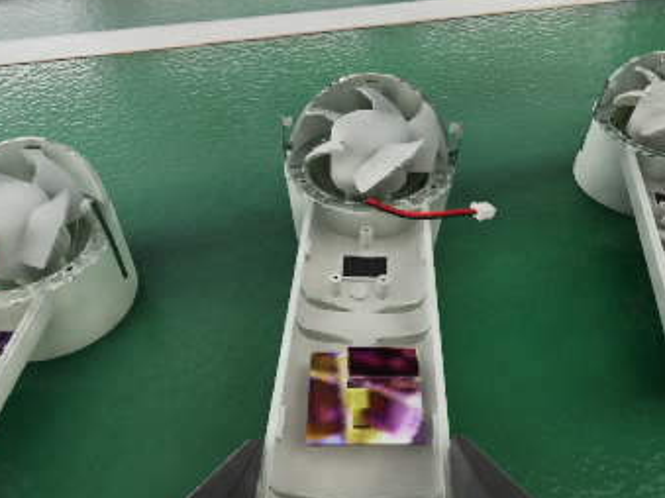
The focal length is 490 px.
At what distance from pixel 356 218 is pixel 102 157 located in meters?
0.171

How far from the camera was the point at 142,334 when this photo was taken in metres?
0.189

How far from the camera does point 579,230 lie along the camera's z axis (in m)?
0.227

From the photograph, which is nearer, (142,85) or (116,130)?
(116,130)

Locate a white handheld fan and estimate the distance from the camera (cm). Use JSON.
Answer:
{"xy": [397, 181], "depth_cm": 18.4}

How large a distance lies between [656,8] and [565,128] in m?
0.238

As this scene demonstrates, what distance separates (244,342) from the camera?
185mm

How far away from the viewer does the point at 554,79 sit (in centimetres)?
33.5

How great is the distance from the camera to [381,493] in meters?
0.112

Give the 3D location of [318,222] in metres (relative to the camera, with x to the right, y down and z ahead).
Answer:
(-0.004, -0.009, 0.178)

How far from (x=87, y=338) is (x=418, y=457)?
0.428 feet

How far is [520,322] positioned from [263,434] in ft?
0.349

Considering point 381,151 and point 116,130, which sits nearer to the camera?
point 381,151

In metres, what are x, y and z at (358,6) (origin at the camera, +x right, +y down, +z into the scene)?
(0.024, -0.200, 0.426)

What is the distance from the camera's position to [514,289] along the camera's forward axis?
20.1 cm

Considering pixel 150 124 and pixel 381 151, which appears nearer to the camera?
pixel 381 151

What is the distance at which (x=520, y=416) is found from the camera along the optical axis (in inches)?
6.31

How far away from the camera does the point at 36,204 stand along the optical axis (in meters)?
0.169
